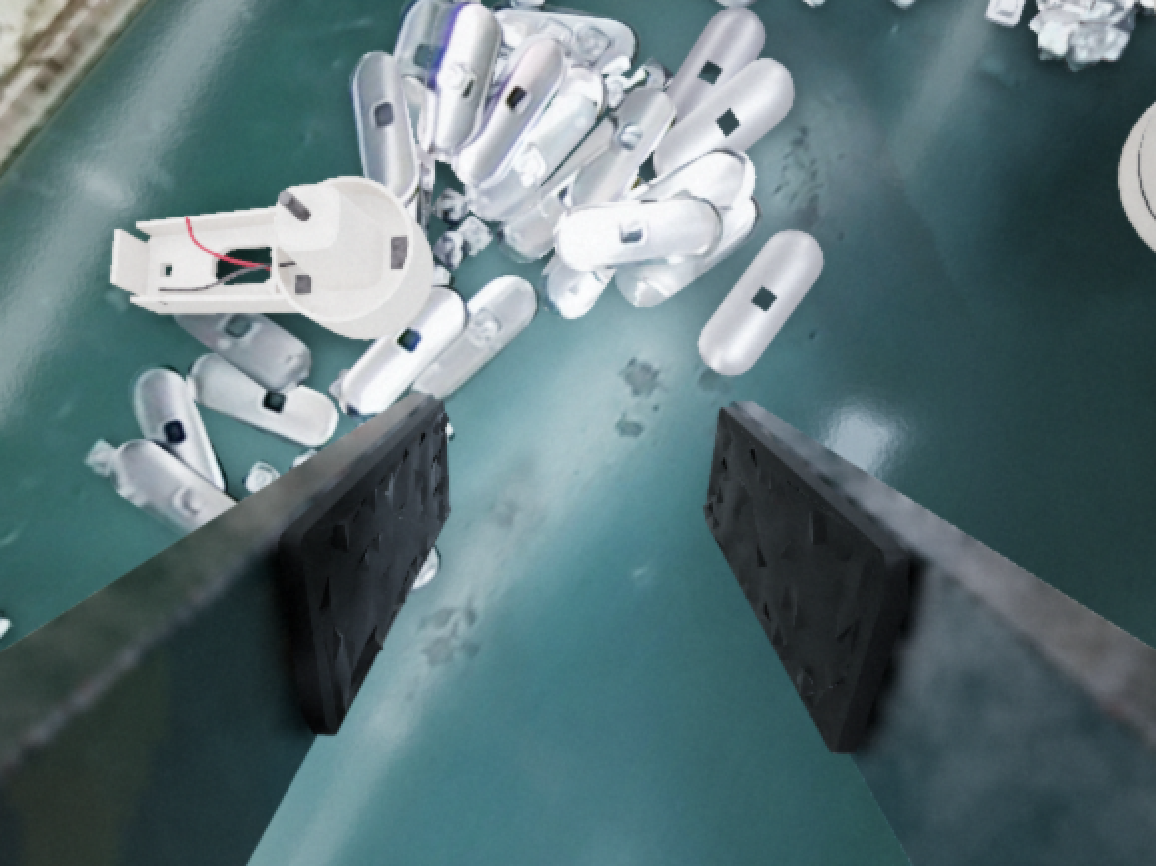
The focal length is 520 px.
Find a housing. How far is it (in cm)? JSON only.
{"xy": [358, 274], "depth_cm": 14.5}
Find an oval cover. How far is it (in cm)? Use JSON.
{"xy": [284, 372], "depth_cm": 16.6}
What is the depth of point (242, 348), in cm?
16.7
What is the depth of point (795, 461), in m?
0.063
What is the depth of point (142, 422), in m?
0.171
